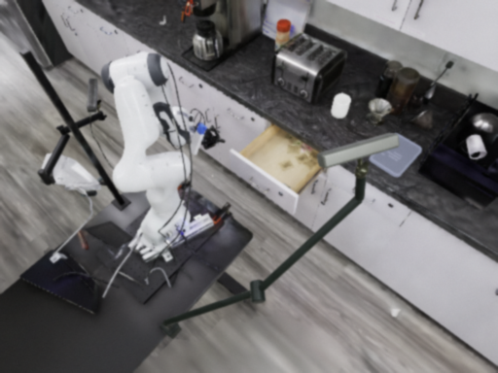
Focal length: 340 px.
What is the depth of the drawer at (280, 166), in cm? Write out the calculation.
Physical span ≈ 35.2 cm
Edges: (249, 143), (308, 186)
Apparent span = √((308 - 249)² + (186 - 143)²) = 73 px
Distance = focal length × physical span / apparent span = 340 × 35.2 / 73 = 163.9 cm
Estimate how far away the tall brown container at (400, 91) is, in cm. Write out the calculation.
Physical span ≈ 9.9 cm
Edges: (391, 86), (410, 96)
Apparent span = √((410 - 391)² + (96 - 86)²) = 21 px
Distance = focal length × physical span / apparent span = 340 × 9.9 / 21 = 160.3 cm
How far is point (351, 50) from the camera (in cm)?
182.8
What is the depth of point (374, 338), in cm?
192.2
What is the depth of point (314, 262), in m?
2.173
